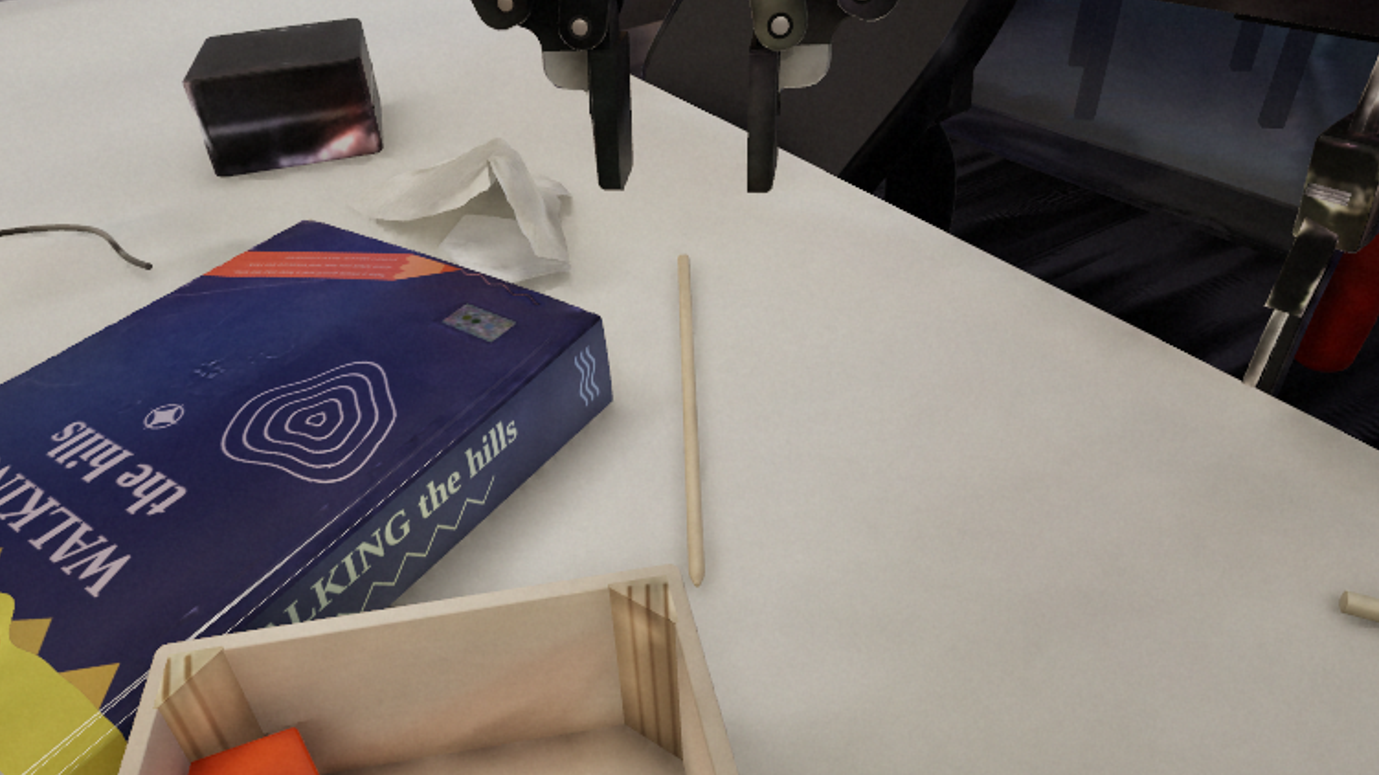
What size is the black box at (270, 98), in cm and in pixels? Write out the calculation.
Real size ~ 12.5 cm
Edges: (193, 110), (376, 82)
Size in pixels = sqrt((376 - 193)**2 + (110 - 82)**2) = 185 px
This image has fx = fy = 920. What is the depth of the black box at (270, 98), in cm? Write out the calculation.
Distance from the camera = focal length * real size / size in pixels = 920 * 12.5 / 185 = 62.2 cm
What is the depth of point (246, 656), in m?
0.227
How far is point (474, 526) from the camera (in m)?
0.335
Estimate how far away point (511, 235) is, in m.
0.525
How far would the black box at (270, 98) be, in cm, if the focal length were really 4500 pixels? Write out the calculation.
Distance from the camera = focal length * real size / size in pixels = 4500 * 12.5 / 185 = 304.1 cm
